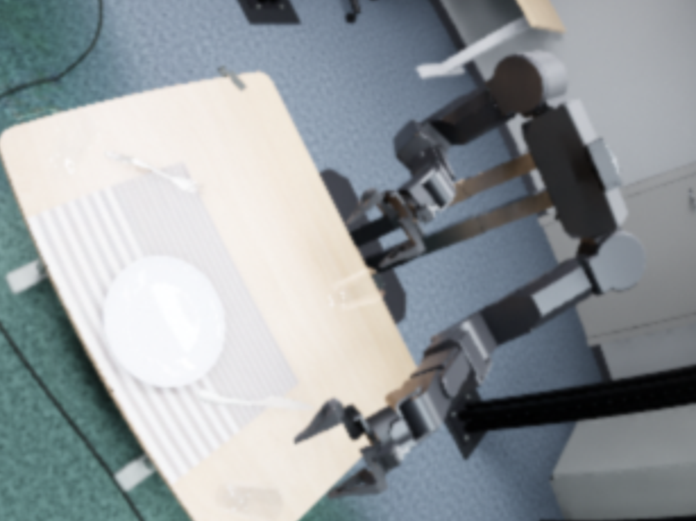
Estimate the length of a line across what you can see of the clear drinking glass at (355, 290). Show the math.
Physical size ≈ 11.3 cm
Endpoints: (326, 300), (382, 281)
Size in the image = √((382 − 326)² + (300 − 281)²) = 59 px
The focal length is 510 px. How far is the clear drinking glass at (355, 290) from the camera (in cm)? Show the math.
Depth = focal length × physical size / size in the image = 510 × 11.3 / 59 = 97.7 cm
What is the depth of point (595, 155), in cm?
81.7
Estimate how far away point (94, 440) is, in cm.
122.7
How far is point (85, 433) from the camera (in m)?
1.213
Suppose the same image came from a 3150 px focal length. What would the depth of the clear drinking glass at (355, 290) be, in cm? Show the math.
Depth = focal length × physical size / size in the image = 3150 × 11.3 / 59 = 603.3 cm
